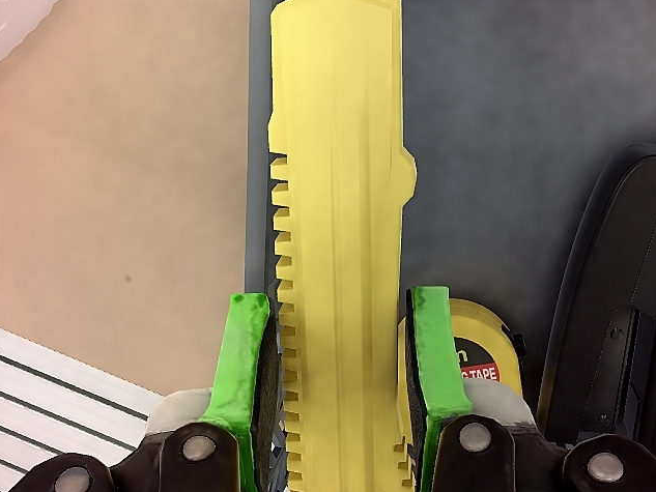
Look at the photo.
Question: Any idea how far the spot at (195, 463) is from the spot at (557, 416)?
(A) 11.2 cm (B) 20.9 cm
Answer: (B)

Question: Any idea how far the black stapler at (619, 256) is from the spot at (399, 8)?
(A) 16.9 cm (B) 67.4 cm (C) 33.8 cm
Answer: (A)

Question: Any idea how far the spot at (95, 134) is from the spot at (154, 185)?
(A) 1.8 cm (B) 3.4 cm
Answer: (B)

Question: Any idea how far the spot at (90, 327) is from the spot at (466, 459)?
(A) 48.3 cm (B) 28.0 cm (C) 16.2 cm
Answer: (B)

Question: Looking at this photo, what's the depth of the black stapler at (619, 256)?
(A) 26.1 cm (B) 46.6 cm (C) 83.2 cm (D) 148.6 cm
Answer: (A)

